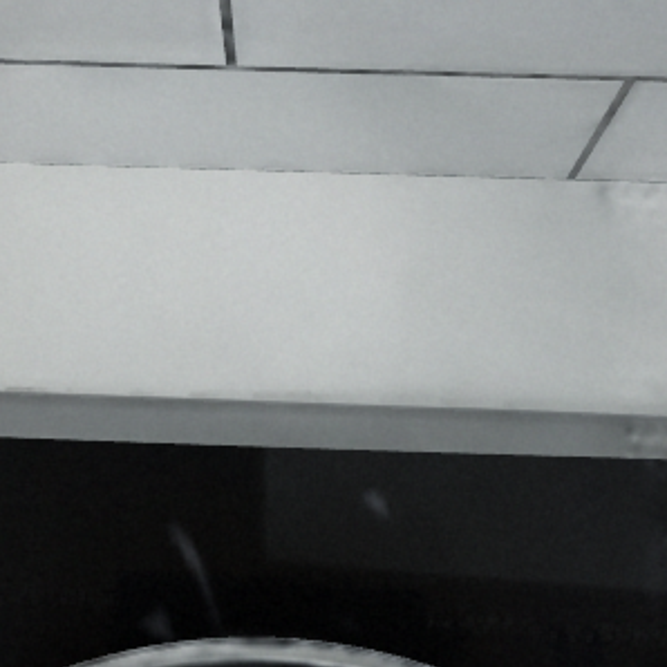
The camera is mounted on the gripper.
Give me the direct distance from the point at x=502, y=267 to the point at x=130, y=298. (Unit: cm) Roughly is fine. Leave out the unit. 6
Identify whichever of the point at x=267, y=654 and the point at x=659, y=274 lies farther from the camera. point at x=659, y=274
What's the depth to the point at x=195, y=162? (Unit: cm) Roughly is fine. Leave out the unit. 19
